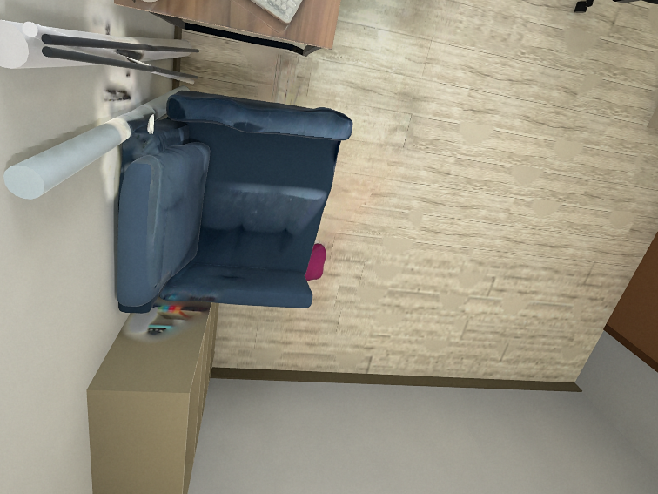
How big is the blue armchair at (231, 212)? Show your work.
True span: about 86.9 cm
Edge pixels: (224, 303), (240, 97)
Span in pixels = sqrt((240 - 224)^2 + (303 - 97)^2) = 207 px
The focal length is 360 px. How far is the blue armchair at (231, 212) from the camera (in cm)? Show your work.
Depth = focal length * true span / span in pixels = 360 * 86.9 / 207 = 151.1 cm
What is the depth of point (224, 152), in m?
1.492
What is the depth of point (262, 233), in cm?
168.1
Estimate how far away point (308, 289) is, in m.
1.662
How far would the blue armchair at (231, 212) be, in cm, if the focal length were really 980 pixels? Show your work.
Depth = focal length * true span / span in pixels = 980 * 86.9 / 207 = 411.4 cm
